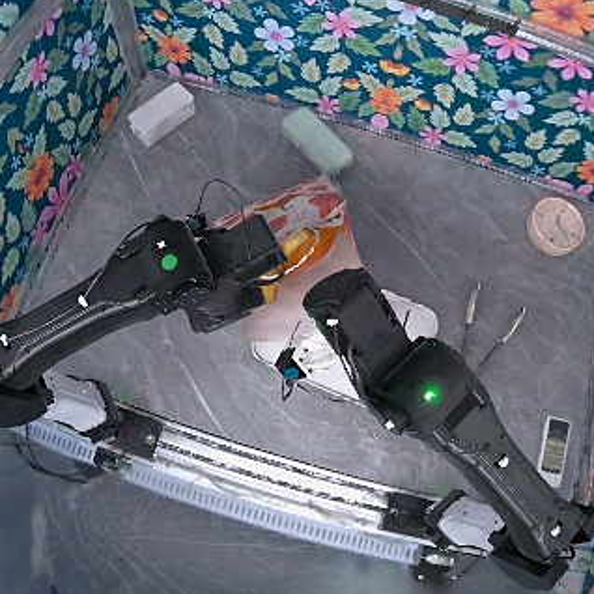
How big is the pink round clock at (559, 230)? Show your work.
True size ≈ 12.4 cm
Endpoints: (534, 205), (575, 246)
Apparent size = √((575 - 534)² + (246 - 205)²) = 58 px
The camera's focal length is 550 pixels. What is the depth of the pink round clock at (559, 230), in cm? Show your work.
Distance from the camera = focal length · true size / apparent size = 550 · 12.4 / 58 = 117.6 cm
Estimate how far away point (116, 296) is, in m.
0.48
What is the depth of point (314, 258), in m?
0.88
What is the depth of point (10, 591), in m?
0.74
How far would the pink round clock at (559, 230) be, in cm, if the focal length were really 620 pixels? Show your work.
Distance from the camera = focal length · true size / apparent size = 620 · 12.4 / 58 = 132.6 cm
